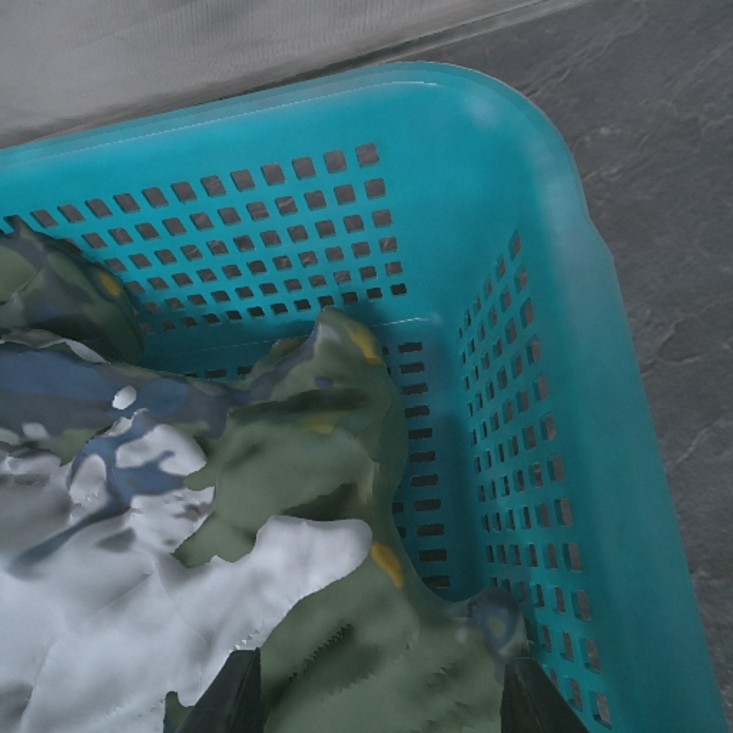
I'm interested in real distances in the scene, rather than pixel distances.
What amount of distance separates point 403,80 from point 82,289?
13.4 cm

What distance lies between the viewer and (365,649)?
0.155m

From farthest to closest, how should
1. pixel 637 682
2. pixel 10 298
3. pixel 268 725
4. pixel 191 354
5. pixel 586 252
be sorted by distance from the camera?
pixel 191 354 > pixel 10 298 > pixel 268 725 > pixel 586 252 > pixel 637 682

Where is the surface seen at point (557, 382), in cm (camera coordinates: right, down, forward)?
(4.6, 0.4, 13.4)

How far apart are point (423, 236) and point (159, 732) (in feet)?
0.622

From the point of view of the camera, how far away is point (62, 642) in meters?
0.177

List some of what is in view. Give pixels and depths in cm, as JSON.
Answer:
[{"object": "teal plastic basket", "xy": [430, 141], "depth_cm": 16.7}]

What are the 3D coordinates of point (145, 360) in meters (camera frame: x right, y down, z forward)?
(-0.106, -0.003, 0.264)

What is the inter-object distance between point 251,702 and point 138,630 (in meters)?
0.114

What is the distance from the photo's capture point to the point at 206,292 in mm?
228

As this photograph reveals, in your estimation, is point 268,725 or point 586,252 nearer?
point 586,252

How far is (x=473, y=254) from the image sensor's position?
19.0 centimetres

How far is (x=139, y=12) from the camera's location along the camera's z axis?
0.285 meters

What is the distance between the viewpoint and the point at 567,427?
130mm

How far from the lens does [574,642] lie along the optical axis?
132 millimetres

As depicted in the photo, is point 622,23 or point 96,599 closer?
point 96,599

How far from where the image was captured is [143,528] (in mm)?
184

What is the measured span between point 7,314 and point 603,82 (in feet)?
0.902
